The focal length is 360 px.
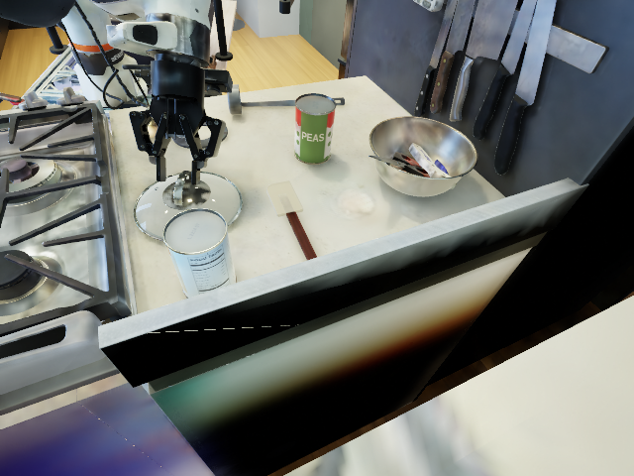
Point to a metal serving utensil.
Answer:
(233,99)

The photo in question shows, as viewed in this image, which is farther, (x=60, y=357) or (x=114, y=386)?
(x=114, y=386)

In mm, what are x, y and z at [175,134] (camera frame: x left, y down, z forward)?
(207, -152, 525)

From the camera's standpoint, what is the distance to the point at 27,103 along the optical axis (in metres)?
0.726

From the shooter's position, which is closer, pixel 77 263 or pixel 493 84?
pixel 77 263

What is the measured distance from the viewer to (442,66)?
719mm

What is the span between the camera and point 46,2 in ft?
1.116

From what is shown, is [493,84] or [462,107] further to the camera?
[462,107]

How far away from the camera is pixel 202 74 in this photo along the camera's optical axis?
0.526 m

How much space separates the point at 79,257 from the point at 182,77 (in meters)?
0.320

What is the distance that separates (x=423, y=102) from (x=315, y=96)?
27.2cm

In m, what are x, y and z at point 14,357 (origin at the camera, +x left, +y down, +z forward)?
(0.303, 0.120, 0.358)

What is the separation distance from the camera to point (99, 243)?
57.8cm

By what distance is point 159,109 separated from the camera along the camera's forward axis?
20.97 inches

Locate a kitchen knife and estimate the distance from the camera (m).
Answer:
(496, 86), 0.622 m

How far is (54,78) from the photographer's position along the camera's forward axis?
111.8 cm

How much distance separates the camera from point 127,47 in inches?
18.91

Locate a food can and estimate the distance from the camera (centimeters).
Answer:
[317, 111], 64.6 centimeters

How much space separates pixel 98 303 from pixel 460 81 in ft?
2.317

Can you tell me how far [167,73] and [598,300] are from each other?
1919 millimetres
